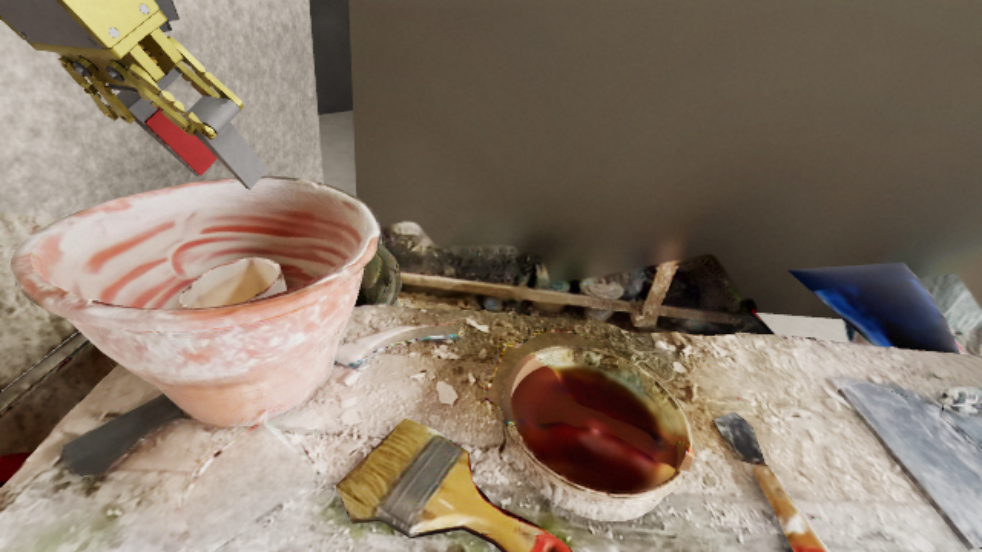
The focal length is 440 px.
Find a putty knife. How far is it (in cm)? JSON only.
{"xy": [735, 442], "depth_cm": 50.0}
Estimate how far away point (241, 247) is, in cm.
51.3
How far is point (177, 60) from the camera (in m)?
0.276
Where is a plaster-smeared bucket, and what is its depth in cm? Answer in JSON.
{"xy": [247, 364], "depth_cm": 35.4}
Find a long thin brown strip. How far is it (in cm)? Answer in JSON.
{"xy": [430, 292], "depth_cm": 179.8}
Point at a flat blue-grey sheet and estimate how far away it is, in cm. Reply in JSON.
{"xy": [949, 462], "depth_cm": 51.2}
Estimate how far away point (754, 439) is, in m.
0.508
